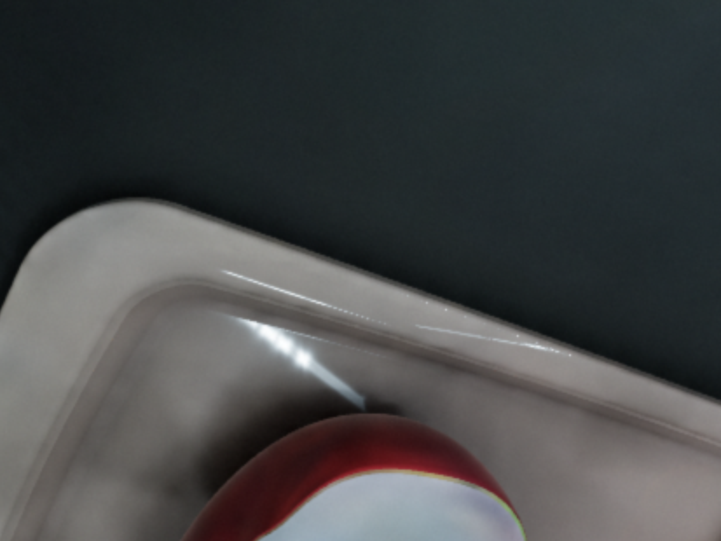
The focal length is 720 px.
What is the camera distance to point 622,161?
0.347 ft

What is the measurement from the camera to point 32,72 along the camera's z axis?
10.2cm

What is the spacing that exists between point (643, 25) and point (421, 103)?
33 millimetres

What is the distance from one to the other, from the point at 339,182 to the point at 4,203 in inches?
1.95

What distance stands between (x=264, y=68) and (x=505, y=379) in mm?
59

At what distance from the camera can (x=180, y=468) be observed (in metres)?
0.120

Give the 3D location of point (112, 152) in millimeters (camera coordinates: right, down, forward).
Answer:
(-36, -18, 106)

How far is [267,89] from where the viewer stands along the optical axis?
0.336 ft

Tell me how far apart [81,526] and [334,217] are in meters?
0.066

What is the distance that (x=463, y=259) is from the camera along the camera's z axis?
0.364 ft

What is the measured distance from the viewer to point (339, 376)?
115 millimetres

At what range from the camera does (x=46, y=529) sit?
123 millimetres

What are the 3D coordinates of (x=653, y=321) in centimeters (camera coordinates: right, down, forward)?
(4.7, 0.8, 11.4)

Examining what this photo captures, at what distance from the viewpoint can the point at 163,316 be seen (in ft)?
0.364

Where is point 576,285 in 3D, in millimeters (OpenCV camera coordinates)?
(34, 2, 112)

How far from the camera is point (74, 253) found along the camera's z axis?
9.7 centimetres
